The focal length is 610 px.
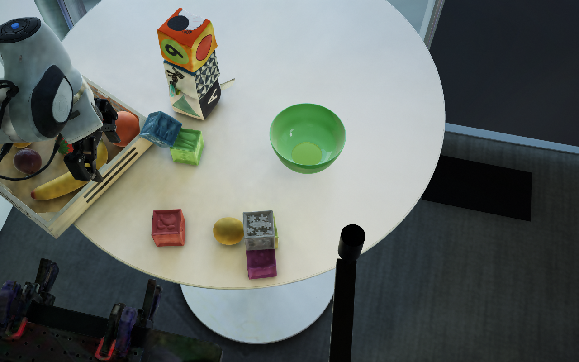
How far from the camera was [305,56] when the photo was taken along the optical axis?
1.439 m

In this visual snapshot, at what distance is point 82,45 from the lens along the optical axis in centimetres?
144.7

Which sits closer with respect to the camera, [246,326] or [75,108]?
[75,108]

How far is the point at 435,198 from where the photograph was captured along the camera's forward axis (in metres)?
2.456

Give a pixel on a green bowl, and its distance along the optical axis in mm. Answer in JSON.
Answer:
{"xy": [306, 141], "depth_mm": 1320}

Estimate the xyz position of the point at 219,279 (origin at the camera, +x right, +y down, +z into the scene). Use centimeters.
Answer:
(-13.3, 18.9, 117.0)

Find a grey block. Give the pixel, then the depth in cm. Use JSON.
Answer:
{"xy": [253, 225], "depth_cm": 110.6}

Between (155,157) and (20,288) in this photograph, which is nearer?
(20,288)

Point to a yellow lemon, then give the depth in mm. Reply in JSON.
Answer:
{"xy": [234, 233], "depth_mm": 1167}

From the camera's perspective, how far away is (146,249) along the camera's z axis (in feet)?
3.933

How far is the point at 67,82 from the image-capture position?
2.994ft

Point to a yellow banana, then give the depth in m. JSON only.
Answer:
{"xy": [55, 186], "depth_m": 1.219}

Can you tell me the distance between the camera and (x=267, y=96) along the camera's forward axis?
138.2cm

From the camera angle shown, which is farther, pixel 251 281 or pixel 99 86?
pixel 99 86

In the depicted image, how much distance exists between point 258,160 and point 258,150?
1.02 inches

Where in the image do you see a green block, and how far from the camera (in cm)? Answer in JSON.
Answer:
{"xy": [182, 153], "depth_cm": 126.5}

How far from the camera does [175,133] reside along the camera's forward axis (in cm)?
124.7

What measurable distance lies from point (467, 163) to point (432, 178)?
173 millimetres

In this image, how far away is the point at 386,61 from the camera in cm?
143.5

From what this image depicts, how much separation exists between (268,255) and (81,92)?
17.22 inches

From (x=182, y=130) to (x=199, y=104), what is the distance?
0.068 m

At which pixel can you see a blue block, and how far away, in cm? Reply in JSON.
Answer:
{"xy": [157, 132], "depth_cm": 122.6}

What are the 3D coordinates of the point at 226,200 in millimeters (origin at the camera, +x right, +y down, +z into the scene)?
(-129, 40, 1253)
